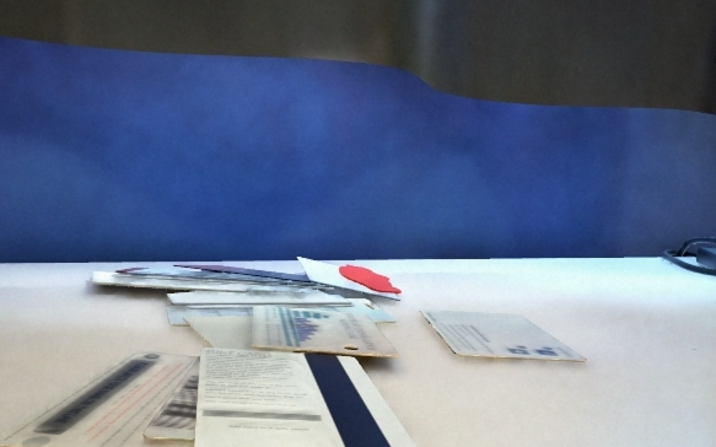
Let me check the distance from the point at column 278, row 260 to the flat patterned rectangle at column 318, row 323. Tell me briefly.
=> Straight line: 8.7 inches.
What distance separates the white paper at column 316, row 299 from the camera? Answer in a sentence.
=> Its depth is about 13.6 inches.
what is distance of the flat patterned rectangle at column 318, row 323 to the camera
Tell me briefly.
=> Estimated at 11.4 inches.
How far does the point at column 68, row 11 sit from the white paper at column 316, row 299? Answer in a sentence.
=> It comes to 8.4 inches.
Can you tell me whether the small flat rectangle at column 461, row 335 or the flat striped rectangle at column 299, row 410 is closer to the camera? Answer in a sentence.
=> That would be the flat striped rectangle.
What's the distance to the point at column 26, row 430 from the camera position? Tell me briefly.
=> Looks like 6.4 inches.
